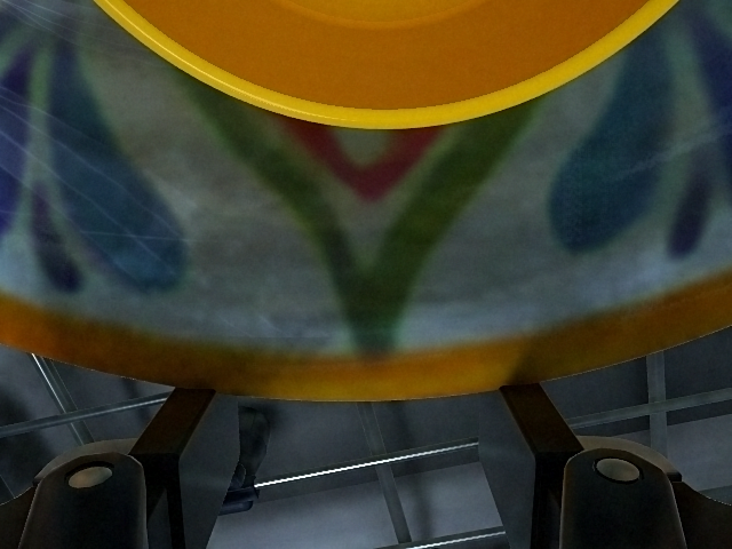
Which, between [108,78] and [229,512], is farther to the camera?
[229,512]

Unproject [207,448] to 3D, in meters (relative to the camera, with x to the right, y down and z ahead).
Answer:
(-0.025, 0.027, 0.096)

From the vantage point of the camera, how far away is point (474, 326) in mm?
96

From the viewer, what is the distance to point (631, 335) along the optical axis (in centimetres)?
9.7

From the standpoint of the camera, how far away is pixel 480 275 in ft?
0.31

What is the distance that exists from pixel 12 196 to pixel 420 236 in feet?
0.19

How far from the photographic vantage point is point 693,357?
0.15 metres

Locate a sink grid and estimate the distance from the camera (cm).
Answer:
(237, 490), 13.3 cm

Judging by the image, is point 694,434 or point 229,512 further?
point 694,434

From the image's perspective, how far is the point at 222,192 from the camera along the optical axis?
0.09 m

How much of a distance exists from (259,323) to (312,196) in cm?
2.2

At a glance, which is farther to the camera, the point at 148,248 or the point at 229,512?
the point at 229,512

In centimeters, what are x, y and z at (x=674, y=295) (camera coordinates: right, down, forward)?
(4.7, 0.3, 9.4)

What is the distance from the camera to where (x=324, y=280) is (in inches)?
3.70

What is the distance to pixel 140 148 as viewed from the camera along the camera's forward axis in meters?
0.09

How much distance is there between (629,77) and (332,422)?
4.10 inches

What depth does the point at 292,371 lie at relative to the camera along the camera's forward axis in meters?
0.10

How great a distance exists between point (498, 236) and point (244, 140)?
0.131 feet
